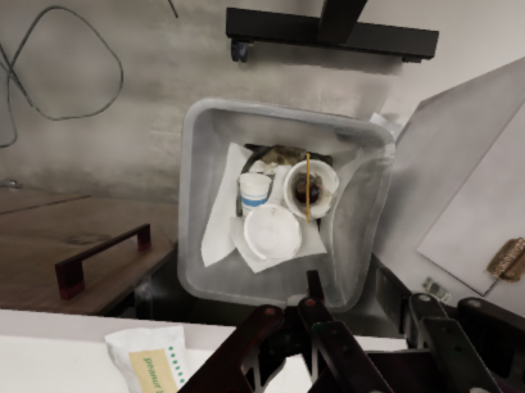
**Question:** Compute the lateral displacement of the white packet seen at (161, 349) from the center of the fingertips. Give it in cm.
**Answer:** 14 to the left

**Question:** Along the gripper frame's vertical axis, how far is the white packet seen at (161, 349) from where the gripper points? Give it in cm.
**Answer:** 8 down

**Question:** how far left or right do the fingers have to go to be in line with the spot at pixel (352, 240)
Give it in cm.
**Answer:** 10 to the right

**Question:** Determine if the end effector, advanced 8 cm along its pointing direction, would still be short of the white packet seen at (161, 349). (Y/N)
**Answer:** N

